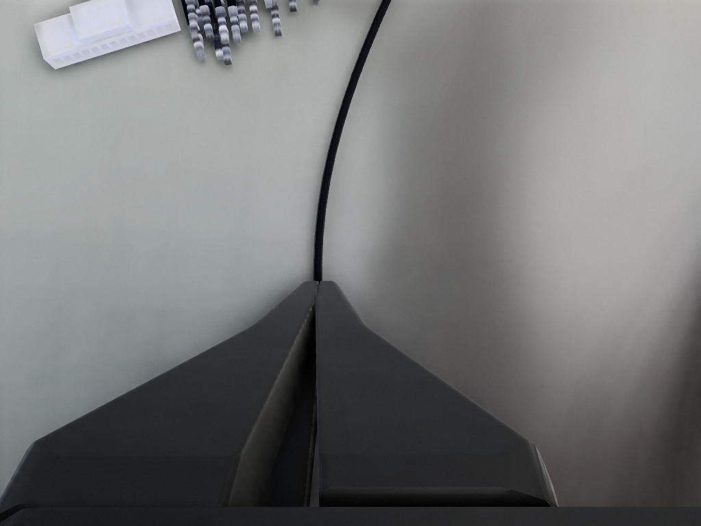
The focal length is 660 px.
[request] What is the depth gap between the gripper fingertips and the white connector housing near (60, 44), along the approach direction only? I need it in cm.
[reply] 3.1cm
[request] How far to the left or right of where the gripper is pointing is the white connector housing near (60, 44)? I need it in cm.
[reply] left 5.4cm
